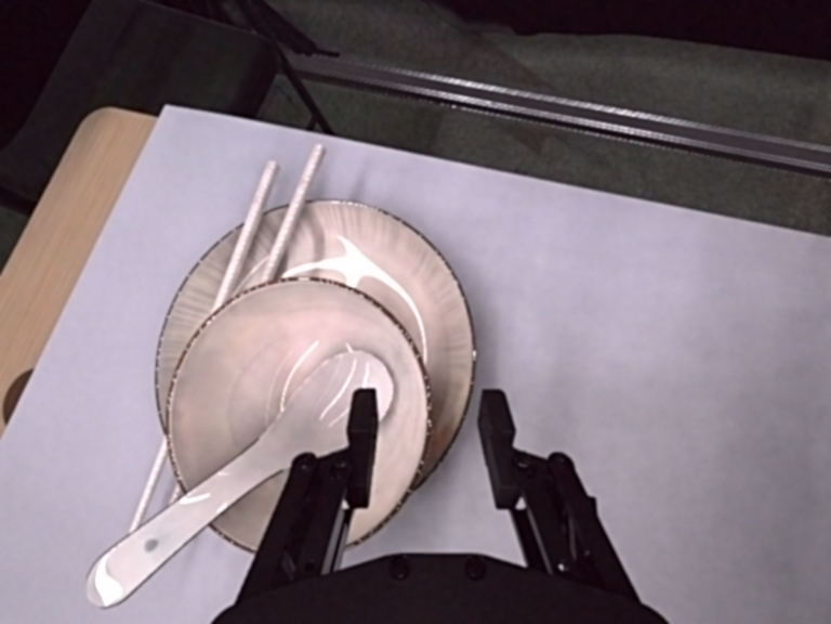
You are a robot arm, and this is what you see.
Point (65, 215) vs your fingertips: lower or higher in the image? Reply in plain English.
In the image, point (65, 215) appears higher than the fingertips.
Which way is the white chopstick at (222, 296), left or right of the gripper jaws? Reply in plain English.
The side of the gripper that the white chopstick at (222, 296) is on is the left.
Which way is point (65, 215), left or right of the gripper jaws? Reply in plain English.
The side of the gripper that point (65, 215) is on is the left.
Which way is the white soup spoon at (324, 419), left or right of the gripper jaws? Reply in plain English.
The side of the gripper that the white soup spoon at (324, 419) is on is the left.
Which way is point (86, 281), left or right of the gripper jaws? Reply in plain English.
The side of the gripper that point (86, 281) is on is the left.
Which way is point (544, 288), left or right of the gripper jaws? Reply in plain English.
The side of the gripper that point (544, 288) is on is the right.
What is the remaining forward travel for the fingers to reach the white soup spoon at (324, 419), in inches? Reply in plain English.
The fingertips would come level with the white soup spoon at (324, 419) after a forward move of 1.7 in.
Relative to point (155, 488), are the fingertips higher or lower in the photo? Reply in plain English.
The fingertips are higher in the photo.
